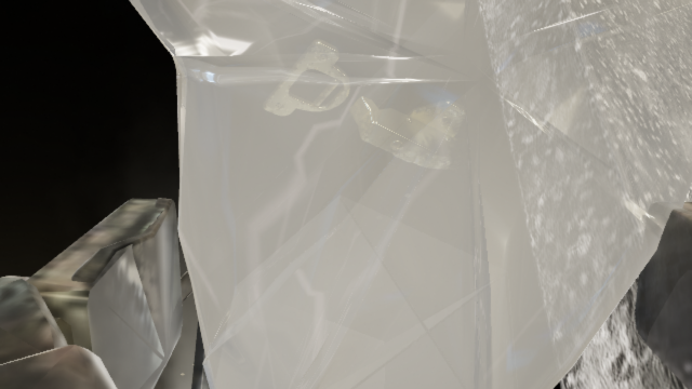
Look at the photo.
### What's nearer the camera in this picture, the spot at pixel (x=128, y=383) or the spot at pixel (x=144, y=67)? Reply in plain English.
Of the spot at pixel (x=128, y=383) and the spot at pixel (x=144, y=67), the shallower in depth is the spot at pixel (x=128, y=383).

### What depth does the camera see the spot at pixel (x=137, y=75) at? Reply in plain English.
From the viewpoint of this photo, the spot at pixel (x=137, y=75) is 351 mm away.

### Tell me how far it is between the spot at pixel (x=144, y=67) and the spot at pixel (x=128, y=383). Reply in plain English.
The Euclidean distance from the spot at pixel (x=144, y=67) to the spot at pixel (x=128, y=383) measures 292 mm.

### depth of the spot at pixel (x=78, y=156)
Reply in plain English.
The depth of the spot at pixel (x=78, y=156) is 405 mm.

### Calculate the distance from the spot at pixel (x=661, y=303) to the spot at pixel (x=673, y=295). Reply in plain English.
The 3D distance between the spot at pixel (x=661, y=303) and the spot at pixel (x=673, y=295) comes to 4 mm.

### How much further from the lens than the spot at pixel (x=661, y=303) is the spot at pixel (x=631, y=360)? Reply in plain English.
The spot at pixel (x=631, y=360) is farther from the camera than the spot at pixel (x=661, y=303) by 62 mm.

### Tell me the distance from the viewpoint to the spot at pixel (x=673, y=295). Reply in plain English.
Looking through the camera, the spot at pixel (x=673, y=295) is about 95 mm away.

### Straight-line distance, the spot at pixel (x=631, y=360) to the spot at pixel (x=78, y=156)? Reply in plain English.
The real-world distance between the spot at pixel (x=631, y=360) and the spot at pixel (x=78, y=156) is approximately 340 mm.

